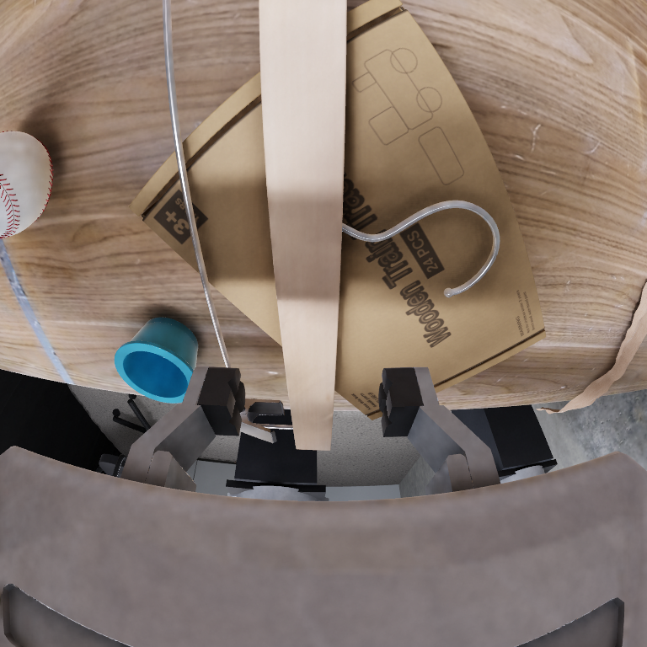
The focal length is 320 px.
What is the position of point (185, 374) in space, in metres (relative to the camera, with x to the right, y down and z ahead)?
(-0.107, 0.040, 0.230)

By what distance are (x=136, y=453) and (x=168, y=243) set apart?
3.90 inches

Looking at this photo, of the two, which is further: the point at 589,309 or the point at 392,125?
the point at 589,309

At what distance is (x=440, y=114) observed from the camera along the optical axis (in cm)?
9.9

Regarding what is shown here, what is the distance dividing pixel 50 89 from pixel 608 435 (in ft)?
4.365

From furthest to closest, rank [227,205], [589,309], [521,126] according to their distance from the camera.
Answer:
1. [589,309]
2. [521,126]
3. [227,205]

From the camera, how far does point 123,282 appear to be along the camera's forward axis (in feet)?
0.731

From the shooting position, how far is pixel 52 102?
122 mm

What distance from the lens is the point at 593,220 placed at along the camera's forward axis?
0.185m

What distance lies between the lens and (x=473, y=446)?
7.4 centimetres

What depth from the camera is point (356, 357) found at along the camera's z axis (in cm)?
18.6

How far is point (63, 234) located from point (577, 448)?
4.476 feet

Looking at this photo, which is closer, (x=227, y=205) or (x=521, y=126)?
(x=227, y=205)

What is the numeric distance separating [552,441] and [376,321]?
124.7 centimetres

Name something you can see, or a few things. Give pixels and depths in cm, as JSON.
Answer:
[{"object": "wooden hanger", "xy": [288, 45], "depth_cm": 7.5}, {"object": "blue round container", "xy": [152, 354], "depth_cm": 26.9}, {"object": "beige wrap", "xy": [637, 331], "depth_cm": 26.5}]

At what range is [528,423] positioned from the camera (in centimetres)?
58.5

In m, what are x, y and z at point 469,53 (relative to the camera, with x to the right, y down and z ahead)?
(0.083, -0.154, 0.122)

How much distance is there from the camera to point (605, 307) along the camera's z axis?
24.5 cm
